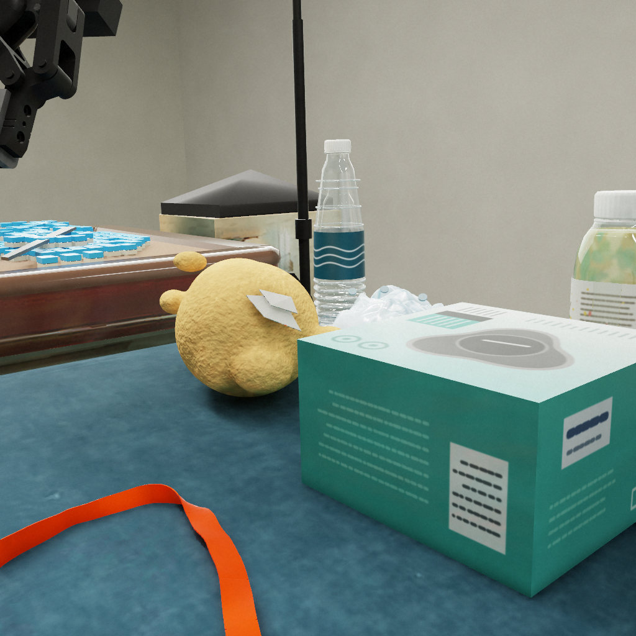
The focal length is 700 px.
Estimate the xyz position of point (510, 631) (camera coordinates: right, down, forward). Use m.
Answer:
(0.083, 0.135, 0.300)

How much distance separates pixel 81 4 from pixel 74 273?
0.744m

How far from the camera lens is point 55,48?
37.2 cm

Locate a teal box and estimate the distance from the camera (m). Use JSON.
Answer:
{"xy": [428, 445], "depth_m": 0.356}

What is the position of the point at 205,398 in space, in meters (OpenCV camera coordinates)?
(-0.099, 0.071, 0.618)

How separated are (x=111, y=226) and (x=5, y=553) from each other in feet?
5.875

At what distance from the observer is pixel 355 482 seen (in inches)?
15.94

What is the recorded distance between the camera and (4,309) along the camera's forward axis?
3.601 ft

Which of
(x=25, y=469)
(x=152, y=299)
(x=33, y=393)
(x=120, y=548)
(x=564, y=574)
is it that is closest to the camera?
(x=564, y=574)

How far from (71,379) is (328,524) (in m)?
0.388

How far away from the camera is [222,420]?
1.843ft

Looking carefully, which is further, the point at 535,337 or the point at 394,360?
the point at 535,337

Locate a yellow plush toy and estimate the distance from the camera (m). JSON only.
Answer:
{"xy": [266, 305], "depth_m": 0.556}

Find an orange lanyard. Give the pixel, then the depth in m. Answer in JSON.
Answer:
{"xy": [198, 517], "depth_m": 0.395}

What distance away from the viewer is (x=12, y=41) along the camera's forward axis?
401 mm

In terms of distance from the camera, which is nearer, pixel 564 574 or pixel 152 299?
pixel 564 574

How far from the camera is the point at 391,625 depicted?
12.05 inches

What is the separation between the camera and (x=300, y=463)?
1.566 ft

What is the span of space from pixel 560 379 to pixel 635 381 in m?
0.055

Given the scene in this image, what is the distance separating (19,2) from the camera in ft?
1.280
